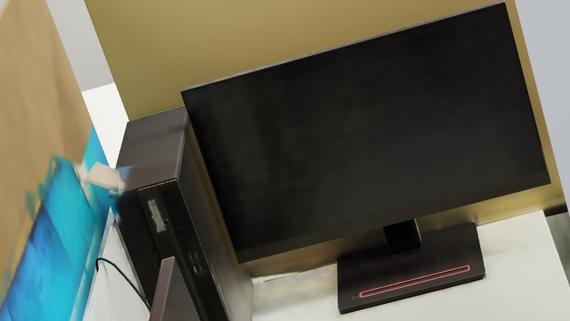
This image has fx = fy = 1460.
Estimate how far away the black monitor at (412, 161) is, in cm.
217.0
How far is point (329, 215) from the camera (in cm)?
220.2
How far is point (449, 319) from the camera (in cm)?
212.4
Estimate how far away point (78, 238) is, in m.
2.018
